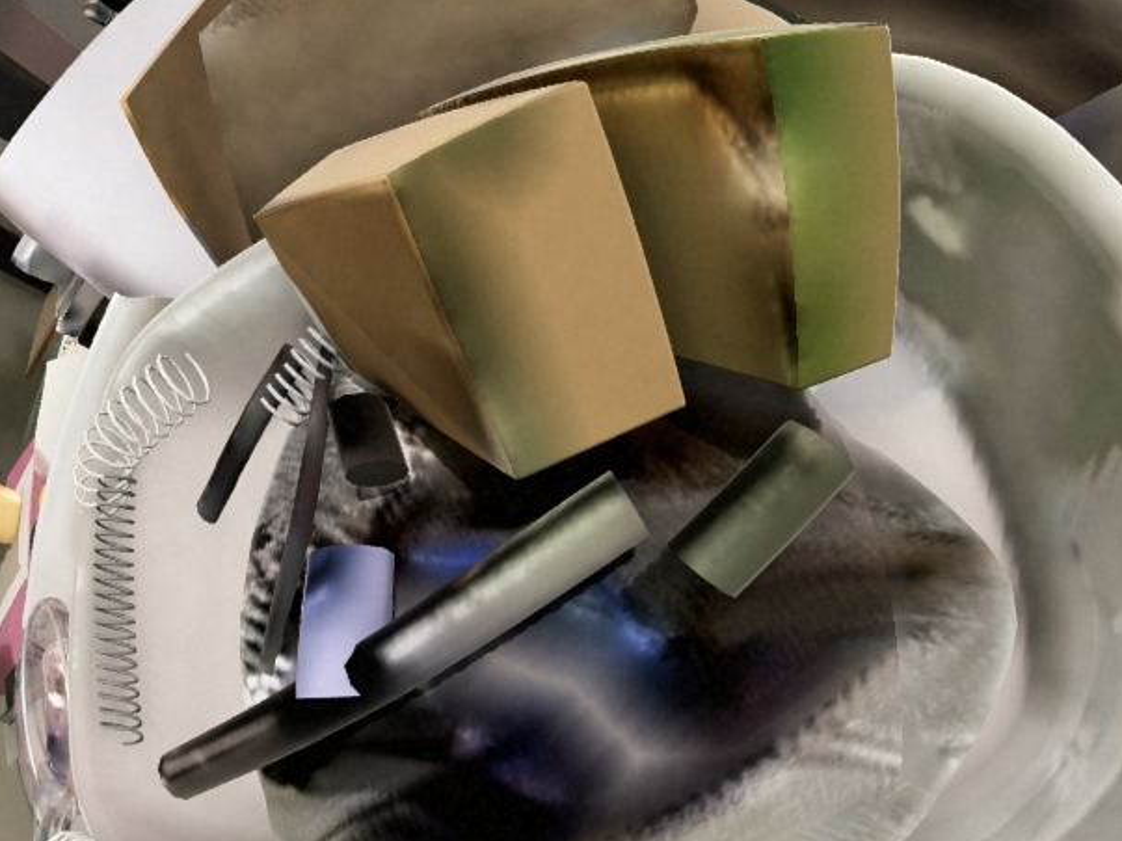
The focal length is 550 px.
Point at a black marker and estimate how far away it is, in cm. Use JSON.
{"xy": [512, 570], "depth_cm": 9.9}
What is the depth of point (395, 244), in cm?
8.5
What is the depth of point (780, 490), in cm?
7.4
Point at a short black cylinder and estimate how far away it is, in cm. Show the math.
Location: (361, 427)
Edge pixels: (350, 394), (381, 485)
Apparent size = sqrt((381 - 350)^2 + (485 - 394)^2) = 96 px
Real size: about 2.3 cm
Distance = focal length * real size / apparent size = 550 * 2.3 / 96 = 13.2 cm
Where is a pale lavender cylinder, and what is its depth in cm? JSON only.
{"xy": [341, 607], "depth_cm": 10.9}
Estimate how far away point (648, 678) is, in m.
0.107
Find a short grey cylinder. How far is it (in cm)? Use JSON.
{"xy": [747, 540], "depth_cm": 7.5}
